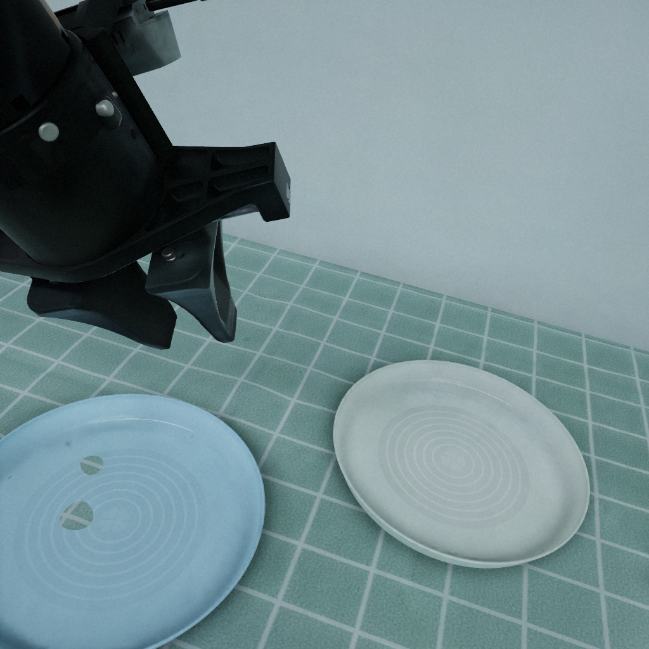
[request] Which has the larger depth value, the white plate at pixel (440, 450) or the surface at (472, 113)? Reply in plain English.
[reply] The surface at (472, 113), I'd say.
[request] In terms of distance from the camera, by what margin does the surface at (317, 389) exceed the surface at (60, 208)? Reply in plain English.
[reply] By about 0.298 m.
[request] Range to the surface at (636, 177)? Reply in plain English.
[reply] That's 0.492 m.
[request] Tell me: the surface at (248, 15) or the surface at (341, 509), which is nearer the camera? Reply in plain English.
[reply] The surface at (341, 509), by the look of it.
[request] Depth estimate for the surface at (546, 103), please. Reply in plain English.
[reply] The depth is 0.482 m.
[request] what is distance between the surface at (546, 103) and the white plate at pixel (440, 450)
Reply in plain English.
[reply] Approximately 0.297 m.
[request] The surface at (317, 389) from the surface at (60, 208), distance? Reply in plain English.
[reply] ~0.321 m
[request] If you stretched a string from the surface at (341, 509) straight to the surface at (472, 113), how long would it be? Reply in plain English.
[reply] Roughly 0.347 m.
